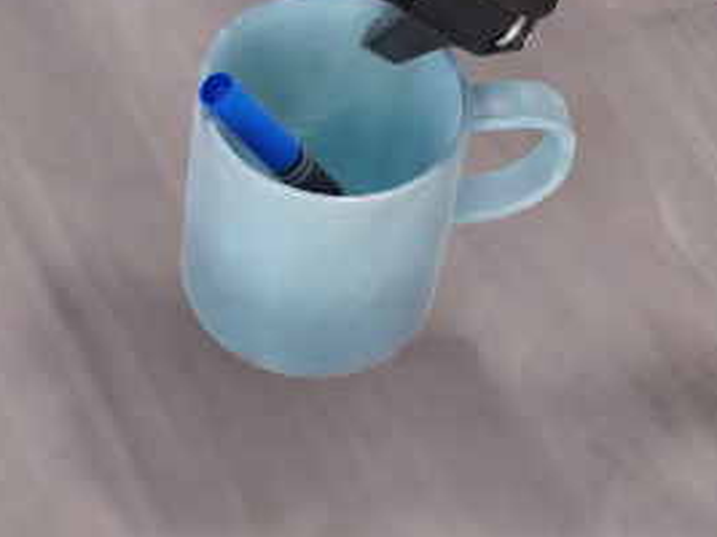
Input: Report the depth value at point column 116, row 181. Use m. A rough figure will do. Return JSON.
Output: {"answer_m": 1.3}
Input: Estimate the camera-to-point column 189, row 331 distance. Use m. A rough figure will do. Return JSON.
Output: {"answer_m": 1.2}
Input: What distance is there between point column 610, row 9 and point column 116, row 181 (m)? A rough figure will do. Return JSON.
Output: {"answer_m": 0.2}
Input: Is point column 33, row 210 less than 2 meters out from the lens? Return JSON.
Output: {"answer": true}
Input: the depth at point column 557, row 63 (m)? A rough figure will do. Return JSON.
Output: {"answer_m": 1.3}
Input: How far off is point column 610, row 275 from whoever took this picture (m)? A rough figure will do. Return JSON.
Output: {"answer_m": 1.3}
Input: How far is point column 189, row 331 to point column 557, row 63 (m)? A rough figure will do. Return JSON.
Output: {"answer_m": 0.2}
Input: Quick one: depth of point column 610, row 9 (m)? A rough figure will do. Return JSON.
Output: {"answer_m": 1.3}
